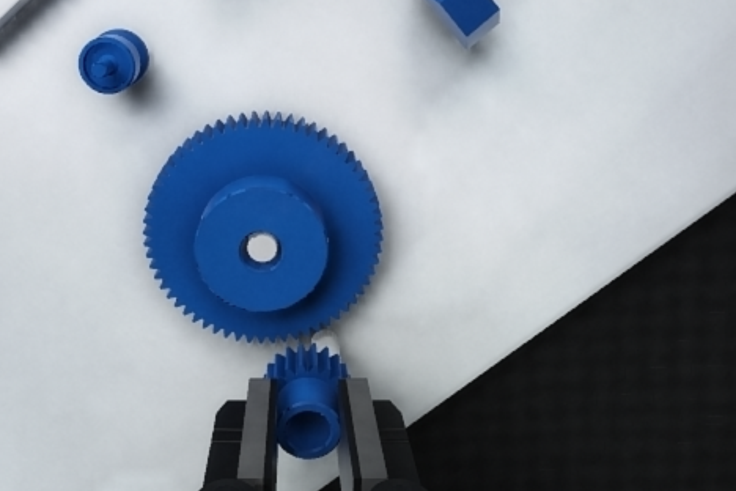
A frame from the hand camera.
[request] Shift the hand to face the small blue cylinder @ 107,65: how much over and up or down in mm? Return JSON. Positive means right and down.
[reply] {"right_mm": -46, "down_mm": -82}
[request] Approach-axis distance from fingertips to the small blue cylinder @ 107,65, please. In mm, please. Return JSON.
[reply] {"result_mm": 22}
